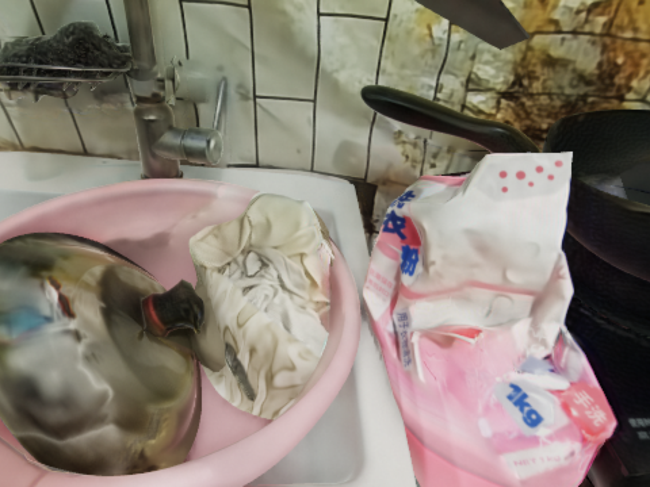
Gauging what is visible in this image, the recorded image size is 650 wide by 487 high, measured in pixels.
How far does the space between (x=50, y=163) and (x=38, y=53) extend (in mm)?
159

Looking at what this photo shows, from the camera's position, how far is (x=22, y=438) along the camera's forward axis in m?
0.263

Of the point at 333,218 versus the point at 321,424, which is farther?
the point at 333,218

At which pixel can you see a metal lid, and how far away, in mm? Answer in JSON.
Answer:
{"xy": [133, 378], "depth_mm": 337}

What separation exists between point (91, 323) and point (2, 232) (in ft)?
0.450

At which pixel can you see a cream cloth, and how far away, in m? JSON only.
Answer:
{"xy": [264, 256], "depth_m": 0.418}

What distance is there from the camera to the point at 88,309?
0.331m

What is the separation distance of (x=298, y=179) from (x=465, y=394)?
35.1 centimetres

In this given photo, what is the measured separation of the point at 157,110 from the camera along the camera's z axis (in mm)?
444

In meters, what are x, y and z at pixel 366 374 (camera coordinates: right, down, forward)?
(0.034, 0.107, 0.329)

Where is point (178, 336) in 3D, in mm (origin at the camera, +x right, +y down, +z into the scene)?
(-154, 97, 422)

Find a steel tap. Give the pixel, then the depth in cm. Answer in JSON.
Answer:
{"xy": [159, 149], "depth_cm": 46.2}

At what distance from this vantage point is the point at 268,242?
1.335ft

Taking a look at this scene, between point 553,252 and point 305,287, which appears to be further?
point 305,287

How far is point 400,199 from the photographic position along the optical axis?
1.078 feet

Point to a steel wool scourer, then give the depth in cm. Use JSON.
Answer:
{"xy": [79, 41], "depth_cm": 38.2}

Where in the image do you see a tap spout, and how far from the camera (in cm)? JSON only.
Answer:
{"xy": [138, 26], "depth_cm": 39.3}

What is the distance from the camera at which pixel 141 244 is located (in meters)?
0.470

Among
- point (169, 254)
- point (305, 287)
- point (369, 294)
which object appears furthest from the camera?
point (169, 254)

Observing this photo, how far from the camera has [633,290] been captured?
1.227 ft

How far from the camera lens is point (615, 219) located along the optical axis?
323mm

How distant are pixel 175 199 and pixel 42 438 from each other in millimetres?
270
